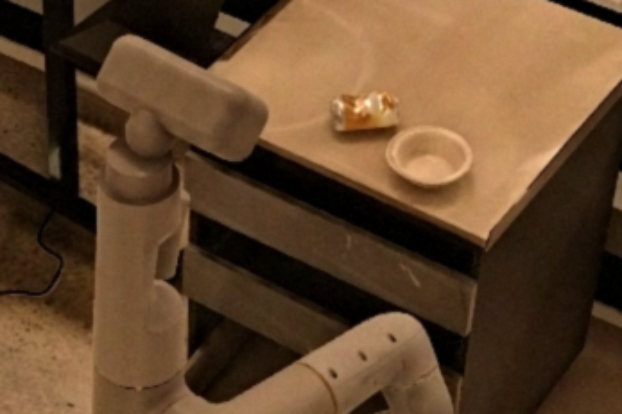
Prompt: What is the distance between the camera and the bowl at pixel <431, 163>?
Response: Around 12.0 feet

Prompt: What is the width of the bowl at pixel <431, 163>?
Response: Around 0.5 feet

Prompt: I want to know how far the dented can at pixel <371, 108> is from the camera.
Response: Around 12.1 feet

